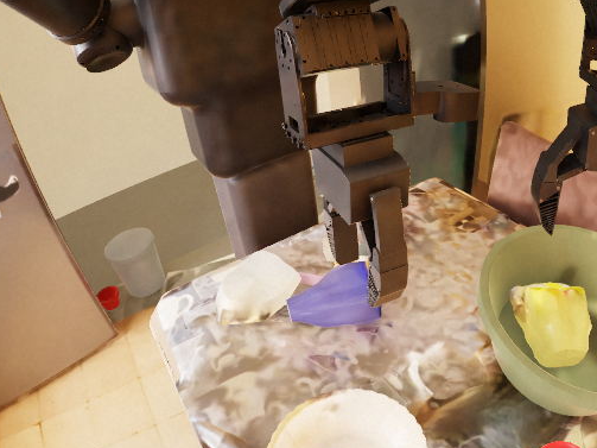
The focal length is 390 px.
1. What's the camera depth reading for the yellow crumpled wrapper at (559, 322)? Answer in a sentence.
Relative to the camera, the yellow crumpled wrapper at (559, 322) sits at a depth of 0.377 metres.
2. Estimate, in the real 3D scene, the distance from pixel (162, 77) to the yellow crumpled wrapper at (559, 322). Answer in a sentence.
The distance separating pixel (162, 77) and the yellow crumpled wrapper at (559, 322) is roughly 0.611 metres.
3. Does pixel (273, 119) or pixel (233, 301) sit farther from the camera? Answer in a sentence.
From the camera's viewpoint, the farther of pixel (273, 119) and pixel (233, 301) is pixel (273, 119).
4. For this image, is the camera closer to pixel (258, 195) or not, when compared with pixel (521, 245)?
Nope
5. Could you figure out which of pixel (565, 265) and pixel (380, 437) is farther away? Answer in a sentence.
For pixel (565, 265) versus pixel (380, 437), the deeper object is pixel (565, 265).
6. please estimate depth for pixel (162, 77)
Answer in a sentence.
Pixel (162, 77) is at a depth of 0.520 metres.
